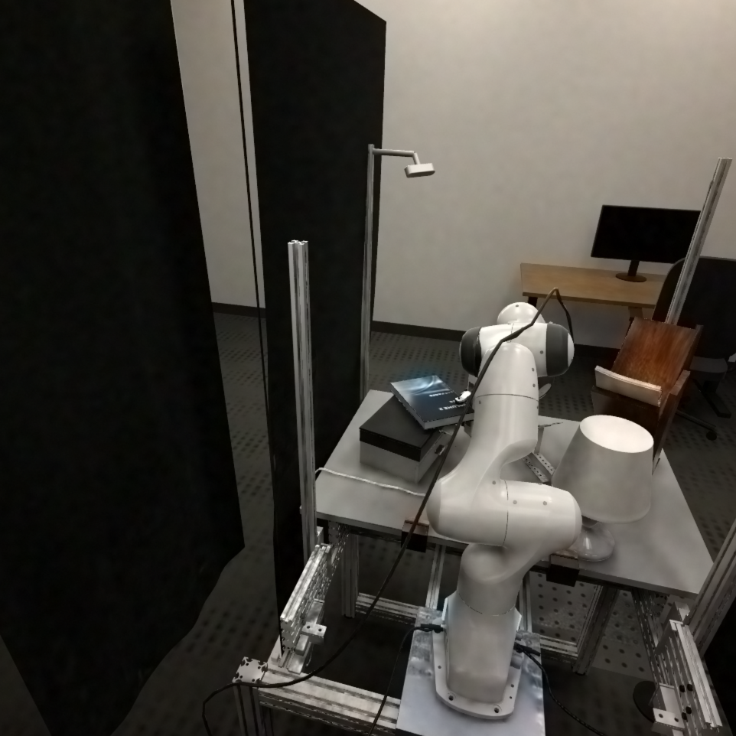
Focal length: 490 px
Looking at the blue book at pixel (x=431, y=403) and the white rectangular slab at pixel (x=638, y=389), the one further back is the blue book.
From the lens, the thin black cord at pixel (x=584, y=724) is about 83.2cm away.
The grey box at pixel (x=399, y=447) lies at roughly 123.7cm from the camera.
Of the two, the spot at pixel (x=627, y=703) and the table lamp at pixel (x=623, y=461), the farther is the spot at pixel (x=627, y=703).
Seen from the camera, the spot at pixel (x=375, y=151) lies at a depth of 145.5cm.
